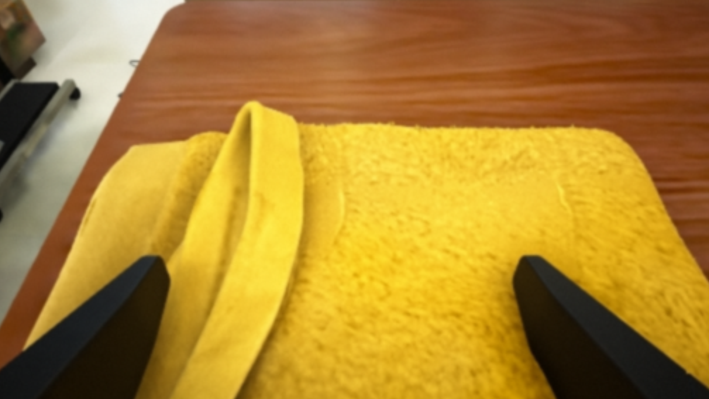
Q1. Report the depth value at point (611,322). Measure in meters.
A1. 0.076 meters

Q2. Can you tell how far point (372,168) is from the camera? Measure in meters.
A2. 0.122 meters

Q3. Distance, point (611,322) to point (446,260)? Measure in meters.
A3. 0.045 meters

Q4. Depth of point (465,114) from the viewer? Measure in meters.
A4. 0.175 meters

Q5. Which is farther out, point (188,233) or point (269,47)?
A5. point (269,47)

